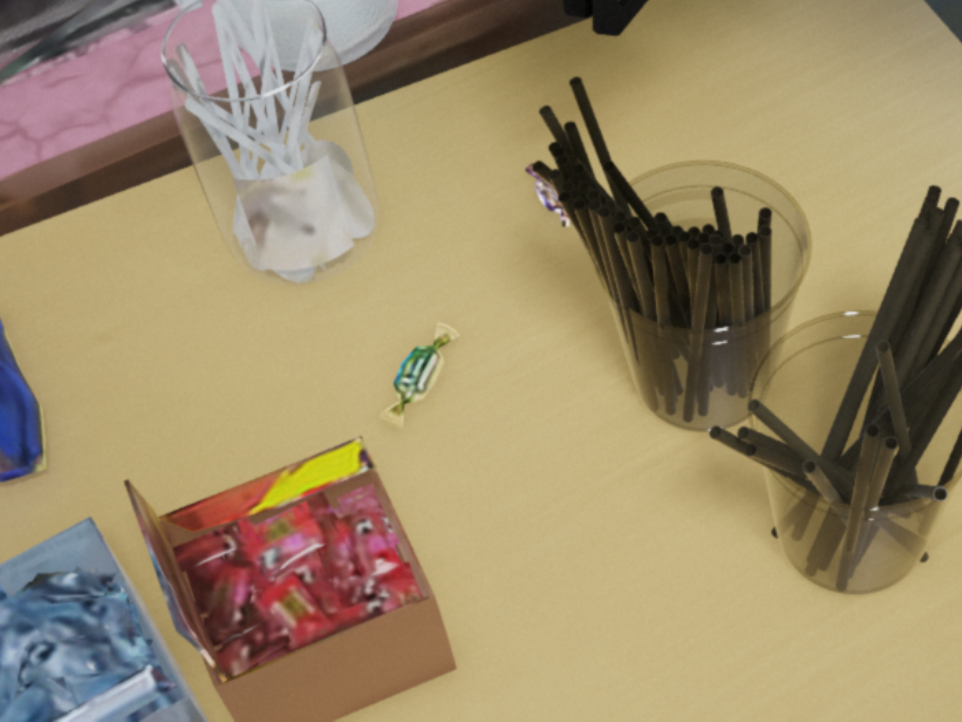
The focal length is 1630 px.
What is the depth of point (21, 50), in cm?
102.8
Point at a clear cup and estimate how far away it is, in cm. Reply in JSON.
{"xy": [824, 559], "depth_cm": 78.7}
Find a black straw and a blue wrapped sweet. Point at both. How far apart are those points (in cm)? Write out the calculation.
Black straw: pixel (592, 131), depth ≈ 79.2 cm
Blue wrapped sweet: pixel (59, 663), depth ≈ 73.9 cm
Difference across the image ≈ 34.4 cm
Depth difference = 79.2 − 73.9 = 5.3 cm
Total distance = √(difference across the image² + depth difference²) = √(34.4² + 5.3²) = 34.8 cm
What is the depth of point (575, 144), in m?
0.758
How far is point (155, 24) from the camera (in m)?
1.088
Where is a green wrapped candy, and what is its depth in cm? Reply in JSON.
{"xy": [428, 358], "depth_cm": 90.5}
